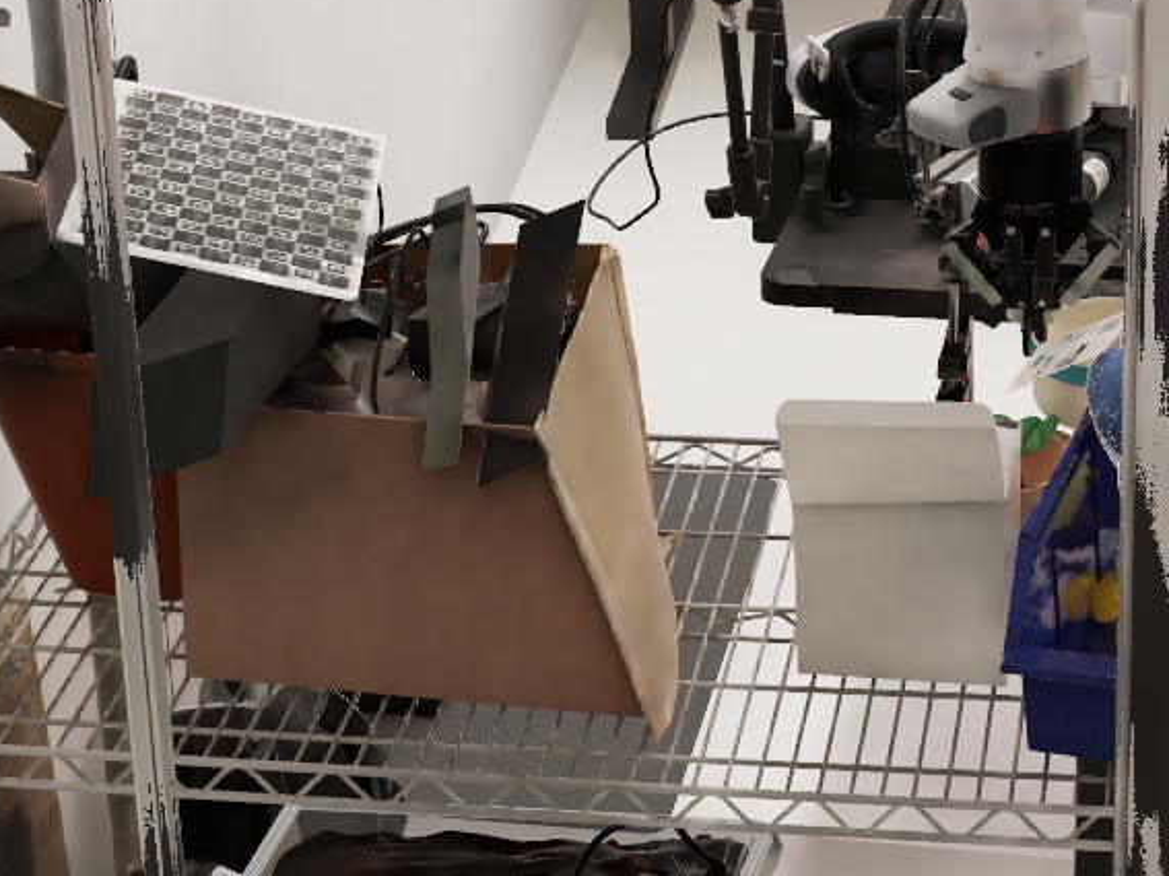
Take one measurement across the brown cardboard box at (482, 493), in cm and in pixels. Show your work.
True size ~ 32.8 cm
Opposite edges: (177, 493), (653, 493)
Apparent size = 653 - 177 = 476 px
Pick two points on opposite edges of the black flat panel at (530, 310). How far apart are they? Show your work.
True size ~ 4.2 cm
Opposite edges: (503, 305), (564, 316)
Apparent size = sqrt((564 - 503)**2 + (316 - 305)**2) = 62 px
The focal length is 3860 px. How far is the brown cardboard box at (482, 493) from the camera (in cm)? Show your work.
Depth = focal length * true size / apparent size = 3860 * 32.8 / 476 = 266.0 cm
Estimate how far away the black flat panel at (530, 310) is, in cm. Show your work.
Depth = focal length * true size / apparent size = 3860 * 4.2 / 62 = 261.5 cm
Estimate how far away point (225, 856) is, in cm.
323.4
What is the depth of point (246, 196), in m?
2.607
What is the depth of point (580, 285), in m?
2.757
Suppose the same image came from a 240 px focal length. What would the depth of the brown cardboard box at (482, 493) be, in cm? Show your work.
Depth = focal length * true size / apparent size = 240 * 32.8 / 476 = 16.5 cm
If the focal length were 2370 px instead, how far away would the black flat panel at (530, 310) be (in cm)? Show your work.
Depth = focal length * true size / apparent size = 2370 * 4.2 / 62 = 160.5 cm
